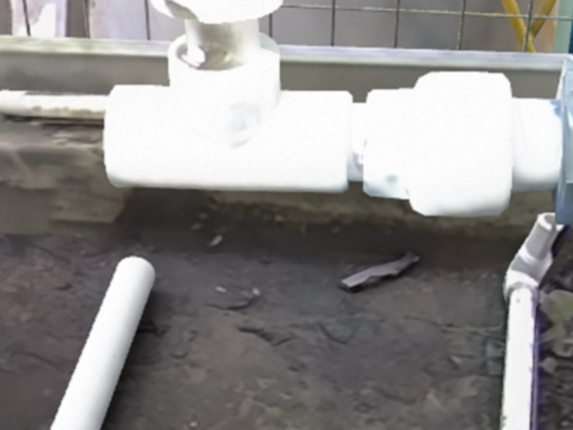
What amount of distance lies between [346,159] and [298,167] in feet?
0.059

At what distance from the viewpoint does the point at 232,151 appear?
0.465 meters

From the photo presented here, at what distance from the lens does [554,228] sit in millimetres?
973

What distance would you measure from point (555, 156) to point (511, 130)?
2.1cm

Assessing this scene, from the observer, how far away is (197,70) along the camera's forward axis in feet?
1.477

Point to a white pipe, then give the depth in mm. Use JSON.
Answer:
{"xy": [79, 426], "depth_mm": 846}

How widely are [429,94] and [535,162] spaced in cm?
4.7

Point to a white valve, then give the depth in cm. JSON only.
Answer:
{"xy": [219, 63], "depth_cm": 45.1}

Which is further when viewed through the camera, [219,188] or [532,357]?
[532,357]

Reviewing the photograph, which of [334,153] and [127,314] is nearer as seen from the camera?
[334,153]

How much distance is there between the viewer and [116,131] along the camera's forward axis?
469mm

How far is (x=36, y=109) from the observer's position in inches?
42.60

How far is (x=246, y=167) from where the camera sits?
1.535 feet

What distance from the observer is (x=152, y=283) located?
1.009m

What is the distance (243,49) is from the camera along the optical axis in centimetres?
45.0

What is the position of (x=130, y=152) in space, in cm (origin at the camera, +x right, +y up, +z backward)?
(-5.9, 2.4, -46.9)

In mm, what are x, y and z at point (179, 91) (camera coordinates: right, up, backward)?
(-40, 46, -458)

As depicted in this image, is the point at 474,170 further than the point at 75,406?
No

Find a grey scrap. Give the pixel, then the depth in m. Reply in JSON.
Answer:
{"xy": [398, 267], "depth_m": 1.043}
